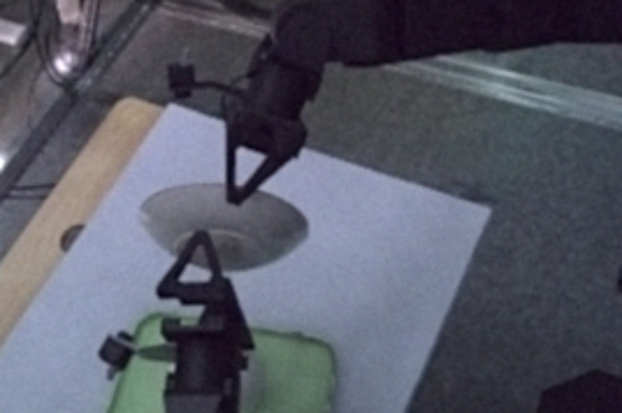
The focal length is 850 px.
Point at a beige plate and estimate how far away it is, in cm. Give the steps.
Position in the image: (275, 223)
Edge pixels: (139, 213), (303, 242)
Size in pixels = sqrt((303 - 139)^2 + (242 - 213)^2) = 167 px
Real size ≈ 17.3 cm
Distance from the camera = focal length * real size / size in pixels = 850 * 17.3 / 167 = 88.1 cm
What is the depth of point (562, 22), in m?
0.829
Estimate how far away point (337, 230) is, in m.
1.107
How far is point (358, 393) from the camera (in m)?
0.970
